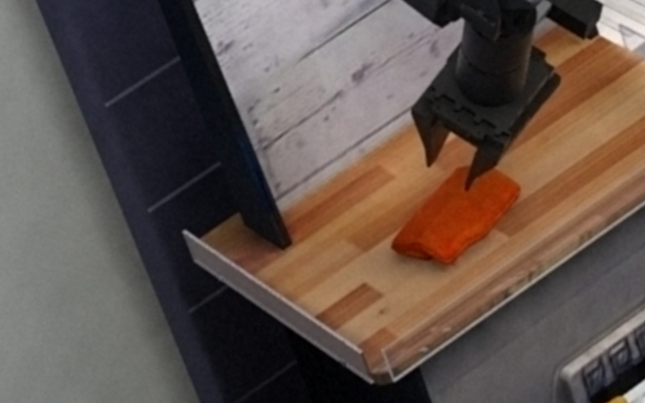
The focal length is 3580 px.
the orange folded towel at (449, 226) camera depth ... 3.0 meters
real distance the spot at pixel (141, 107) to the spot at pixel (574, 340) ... 0.4 meters
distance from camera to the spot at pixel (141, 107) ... 3.1 meters
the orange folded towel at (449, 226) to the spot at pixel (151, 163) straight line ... 0.3 meters
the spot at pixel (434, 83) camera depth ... 2.9 meters
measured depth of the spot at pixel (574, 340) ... 3.1 meters
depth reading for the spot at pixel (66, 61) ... 3.1 meters
